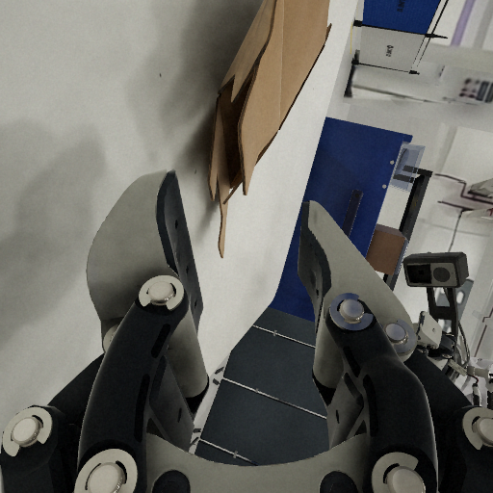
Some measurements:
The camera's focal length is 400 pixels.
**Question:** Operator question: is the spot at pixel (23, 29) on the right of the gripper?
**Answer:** No.

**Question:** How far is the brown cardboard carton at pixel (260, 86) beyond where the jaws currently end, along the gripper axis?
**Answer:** 5.2 cm.

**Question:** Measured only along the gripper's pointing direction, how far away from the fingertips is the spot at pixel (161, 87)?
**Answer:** 5.8 cm.

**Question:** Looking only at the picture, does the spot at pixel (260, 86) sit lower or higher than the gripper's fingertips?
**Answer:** Higher.

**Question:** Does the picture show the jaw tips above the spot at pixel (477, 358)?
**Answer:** Yes.

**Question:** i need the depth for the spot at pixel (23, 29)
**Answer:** 9.3 cm.

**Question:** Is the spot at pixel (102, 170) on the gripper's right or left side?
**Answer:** Left.

